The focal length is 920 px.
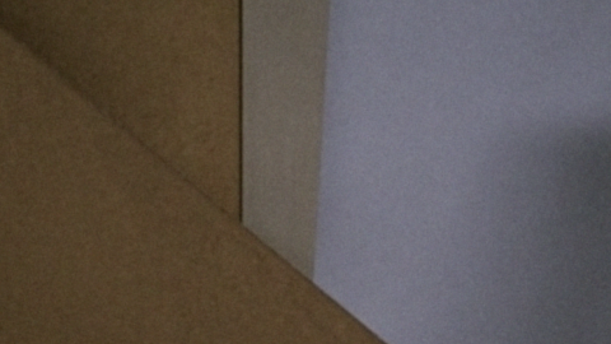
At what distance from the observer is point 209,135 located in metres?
0.220

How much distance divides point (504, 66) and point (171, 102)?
0.363ft

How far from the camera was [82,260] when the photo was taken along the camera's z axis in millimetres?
162

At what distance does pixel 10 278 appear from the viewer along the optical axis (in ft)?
0.526

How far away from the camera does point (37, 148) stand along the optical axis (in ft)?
0.516

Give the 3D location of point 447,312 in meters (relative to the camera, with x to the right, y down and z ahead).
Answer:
(0.049, 0.049, 0.324)

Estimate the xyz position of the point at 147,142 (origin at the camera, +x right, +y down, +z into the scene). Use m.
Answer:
(-0.037, -0.007, 0.213)

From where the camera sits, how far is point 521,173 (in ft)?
0.995

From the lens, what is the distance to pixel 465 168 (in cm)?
29.0

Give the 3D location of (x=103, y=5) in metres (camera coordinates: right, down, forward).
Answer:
(-0.042, -0.035, 0.191)

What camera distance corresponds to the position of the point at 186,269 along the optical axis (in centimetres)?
16.5

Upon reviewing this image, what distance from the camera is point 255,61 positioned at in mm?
214

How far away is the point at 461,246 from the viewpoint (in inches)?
12.15
